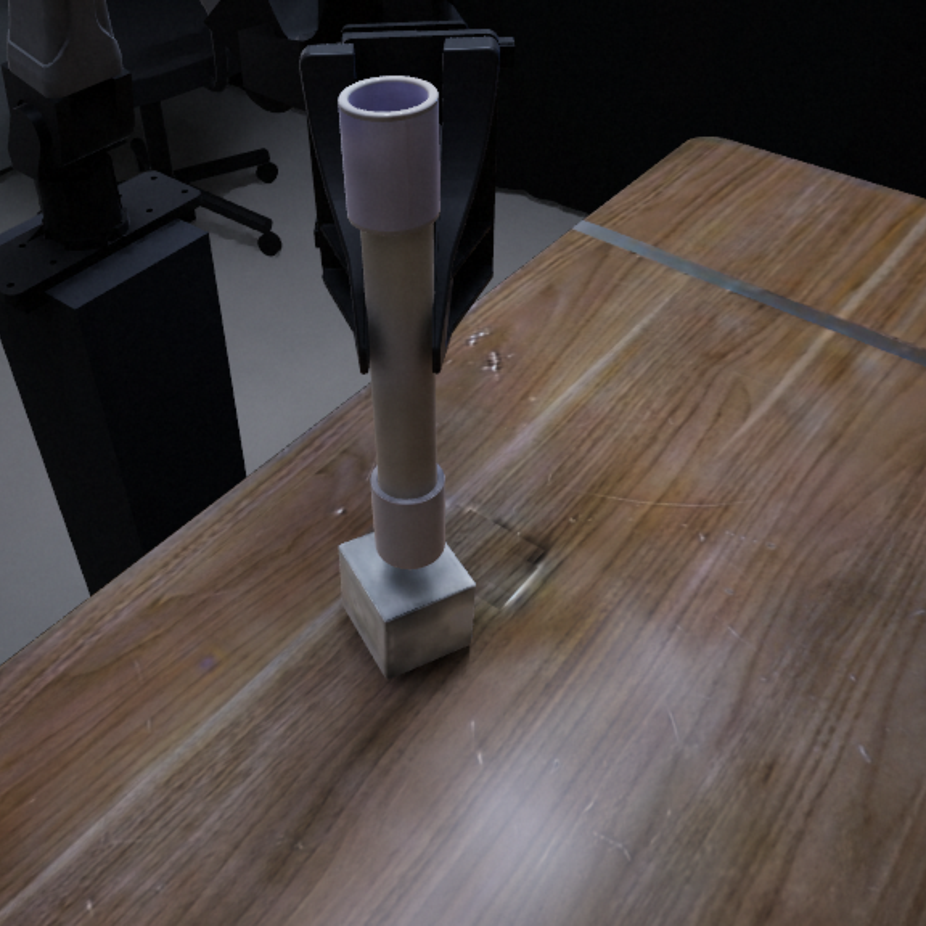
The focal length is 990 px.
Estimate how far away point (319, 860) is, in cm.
43.9
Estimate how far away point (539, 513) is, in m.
0.586
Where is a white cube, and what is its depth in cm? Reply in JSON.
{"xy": [402, 630], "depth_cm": 48.2}
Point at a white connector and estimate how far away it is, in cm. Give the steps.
Location: (396, 106)
Endpoints: (387, 75), (391, 236)
Size in the image = sqrt((391 - 387)**2 + (236 - 75)**2) = 161 px
Physical size ~ 5.4 cm
Distance from the camera = focal length * physical size / size in the image = 990 * 5.4 / 161 = 33.2 cm
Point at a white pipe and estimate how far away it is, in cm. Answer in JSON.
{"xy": [394, 272], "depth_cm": 36.0}
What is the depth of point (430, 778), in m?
0.466
